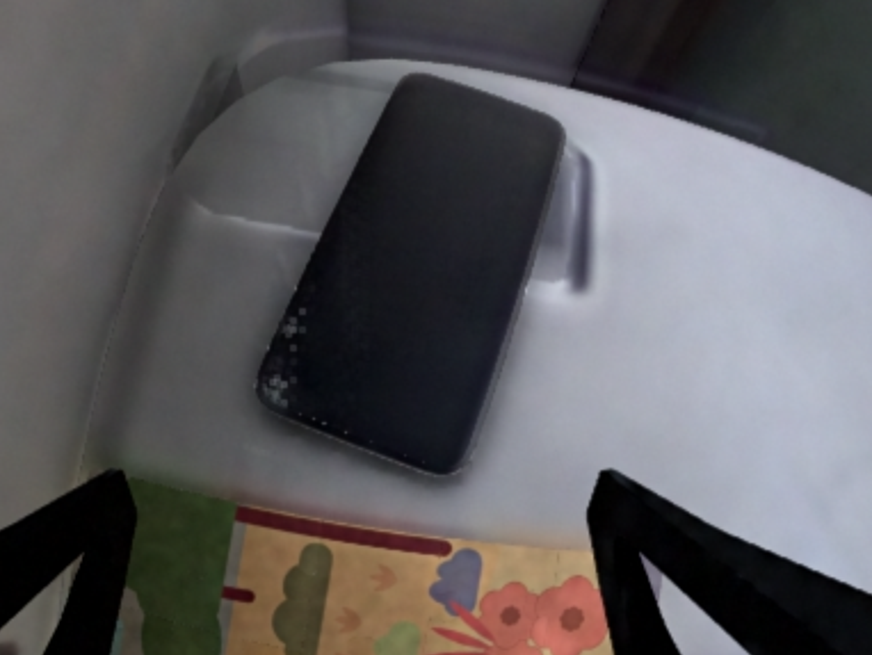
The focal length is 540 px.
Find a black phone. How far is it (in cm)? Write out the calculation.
Position in the image: (375, 364)
Edge pixels: (322, 232), (520, 306)
Apparent span = √((520 - 322)² + (306 - 232)²) = 211 px
True span ≈ 8.3 cm
Distance = focal length · true span / apparent span = 540 · 8.3 / 211 = 21.2 cm
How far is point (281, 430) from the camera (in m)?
0.20
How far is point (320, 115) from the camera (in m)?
0.24
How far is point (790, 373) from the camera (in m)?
0.21
